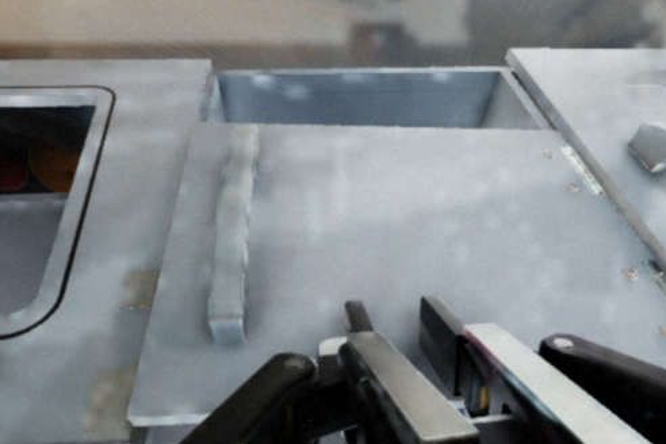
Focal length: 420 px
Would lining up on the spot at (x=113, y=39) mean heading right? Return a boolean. false
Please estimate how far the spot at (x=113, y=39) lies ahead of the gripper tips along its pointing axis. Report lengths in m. around 0.285 metres
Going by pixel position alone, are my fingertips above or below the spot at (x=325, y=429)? above
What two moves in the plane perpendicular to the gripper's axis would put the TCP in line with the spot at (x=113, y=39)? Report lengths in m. left: 0.196 metres, up: 0.156 metres
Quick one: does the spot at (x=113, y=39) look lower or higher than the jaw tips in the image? higher
